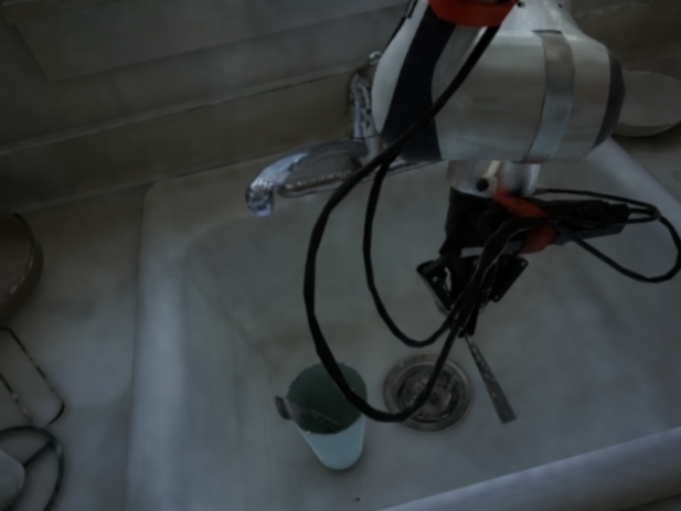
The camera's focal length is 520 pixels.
Q1. does the camera sit more than 200 mm from the faucet at (278, 176)
Format: JSON
A1. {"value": true}

Q2. Along the viewing direction, how far away is the fork at (500, 406), in mm? Format: JSON
A2. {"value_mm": 548}

Q3. Which of these is closer to the viewer: the spot at (251, 350) or the spot at (531, 233)? Format: JSON
A3. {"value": "spot at (531, 233)"}

Q4. Looking at this photo, what's the depth of the spot at (592, 263), in mm? Format: JSON
A4. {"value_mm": 697}

Q5. Verify: the spot at (191, 8) has smaller depth from the camera than the spot at (532, 214). Format: JSON
A5. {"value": false}

Q6. Please compute the straight-line distance between the fork at (500, 406) and the spot at (532, 214). I need it in mm. Format: JSON
A6. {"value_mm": 223}

